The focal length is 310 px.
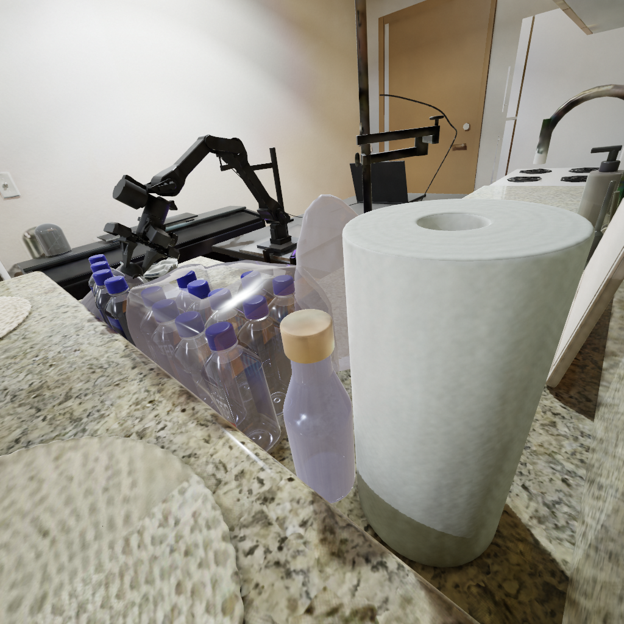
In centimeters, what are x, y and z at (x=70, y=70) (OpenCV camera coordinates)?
(-126.5, -126.5, 165.1)

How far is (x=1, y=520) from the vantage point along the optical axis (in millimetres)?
242

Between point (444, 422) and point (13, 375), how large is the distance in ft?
1.757

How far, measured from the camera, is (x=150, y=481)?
0.843 ft

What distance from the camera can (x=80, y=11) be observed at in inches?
63.78

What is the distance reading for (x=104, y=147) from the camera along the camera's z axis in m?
1.838

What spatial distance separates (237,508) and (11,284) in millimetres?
896

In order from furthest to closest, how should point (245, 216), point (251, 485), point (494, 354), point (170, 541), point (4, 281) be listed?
1. point (245, 216)
2. point (4, 281)
3. point (251, 485)
4. point (170, 541)
5. point (494, 354)

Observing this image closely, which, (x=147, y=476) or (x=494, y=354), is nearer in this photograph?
(x=494, y=354)

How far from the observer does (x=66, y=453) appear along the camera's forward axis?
0.957ft

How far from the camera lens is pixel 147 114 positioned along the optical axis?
1.958 metres

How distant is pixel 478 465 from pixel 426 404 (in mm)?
65

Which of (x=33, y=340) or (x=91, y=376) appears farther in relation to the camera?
(x=33, y=340)

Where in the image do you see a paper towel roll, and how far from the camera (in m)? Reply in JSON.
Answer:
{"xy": [498, 267], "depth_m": 0.143}

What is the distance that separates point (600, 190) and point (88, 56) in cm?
237.7

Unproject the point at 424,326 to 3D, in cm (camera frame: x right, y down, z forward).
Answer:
(6.0, 0.8, 16.9)

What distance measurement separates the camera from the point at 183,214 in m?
2.189

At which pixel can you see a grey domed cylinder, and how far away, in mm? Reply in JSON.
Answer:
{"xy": [47, 235], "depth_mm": 1628}

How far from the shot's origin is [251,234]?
1514mm
